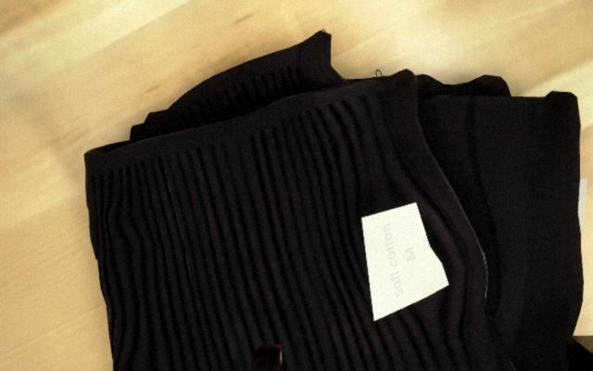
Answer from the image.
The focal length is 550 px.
Taking depth into account, pixel (208,31) and pixel (191,283) are 112 mm apart.
Taking depth into account, pixel (132,313) and pixel (240,292) are 50 mm apart.
Taking depth into account, pixel (247,7) and pixel (430,31) are 83 mm apart.
The range from the camera to pixel (438,248) is 225 mm.
The z-distance from the camera to pixel (247,7) is 246 mm.
The photo places pixel (191,283) at a depth of 232 mm.
The range from the camera to pixel (430,31) is 246 mm.
The camera sees pixel (208,31) at a depth of 248 mm.
